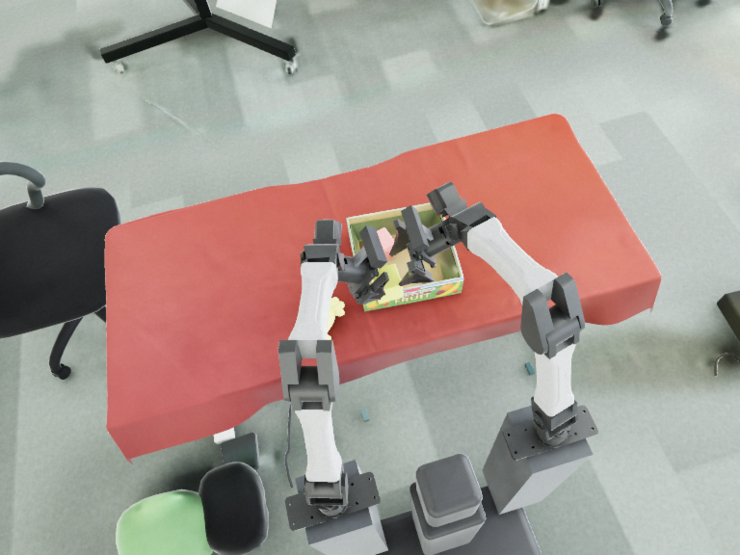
Question: quick q: point [280, 544] under 80 centimetres from the cam? Return a boolean.
Answer: False

Question: quick q: point [539, 101] under 600 centimetres from the cam? Return a boolean.
Answer: True

Question: quick q: point [524, 543] under 420 centimetres from the cam? Return a boolean.
Answer: True

Question: quick q: point [375, 428] under 94 centimetres from the cam? Return a boolean.
Answer: False

Question: quick q: point [470, 103] under 600 centimetres from the cam? Return a boolean.
Answer: True

Question: quick q: point [91, 440] under 300 centimetres from the cam? Return a boolean.
Answer: True

Question: For this image, determine the depth of point [515, 535]. Answer in cm. No need to be exact. Don't use digits.
Answer: One hundred seventy-two centimetres

